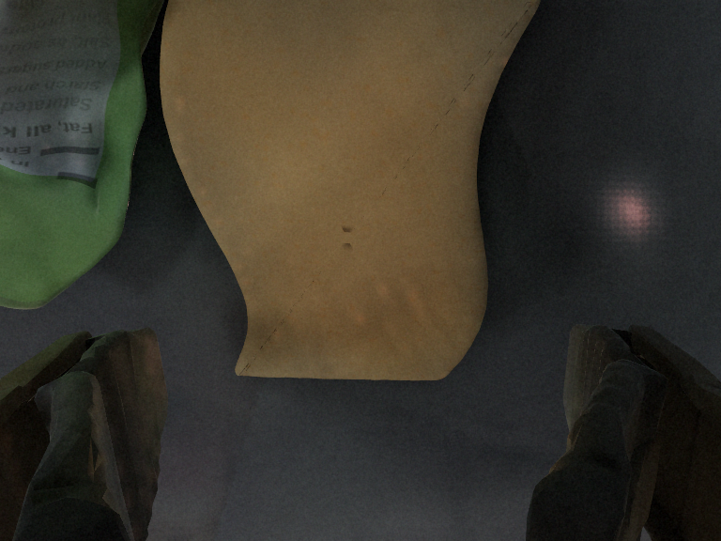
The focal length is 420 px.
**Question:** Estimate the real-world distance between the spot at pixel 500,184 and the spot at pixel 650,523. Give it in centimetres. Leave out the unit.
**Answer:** 8.7

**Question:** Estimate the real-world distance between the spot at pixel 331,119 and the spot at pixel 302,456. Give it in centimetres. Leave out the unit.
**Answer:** 17.0

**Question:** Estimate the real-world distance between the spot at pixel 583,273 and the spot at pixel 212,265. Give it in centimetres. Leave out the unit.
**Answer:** 12.4

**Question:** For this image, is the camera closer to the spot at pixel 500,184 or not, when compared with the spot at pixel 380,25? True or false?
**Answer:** false

